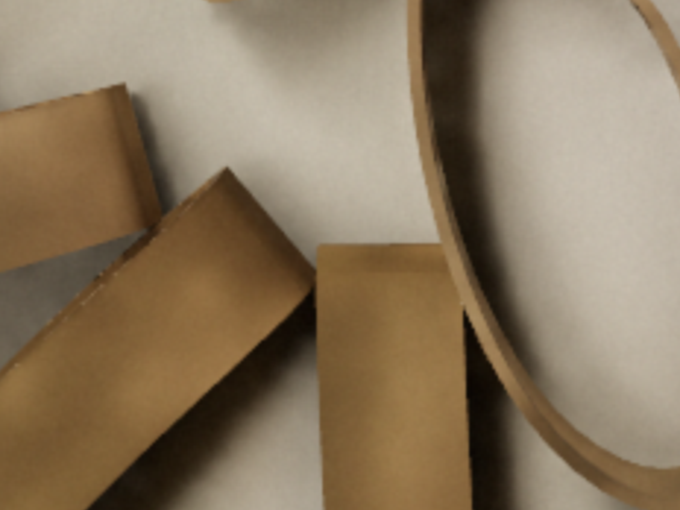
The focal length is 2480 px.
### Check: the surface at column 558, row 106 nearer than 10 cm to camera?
no

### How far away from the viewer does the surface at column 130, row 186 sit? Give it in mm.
216 mm

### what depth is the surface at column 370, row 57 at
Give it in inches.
8.7 in

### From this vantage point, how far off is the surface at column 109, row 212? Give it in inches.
8.4 in

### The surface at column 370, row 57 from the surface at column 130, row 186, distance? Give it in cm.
2.4 cm

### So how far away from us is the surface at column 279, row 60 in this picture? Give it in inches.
8.7 in

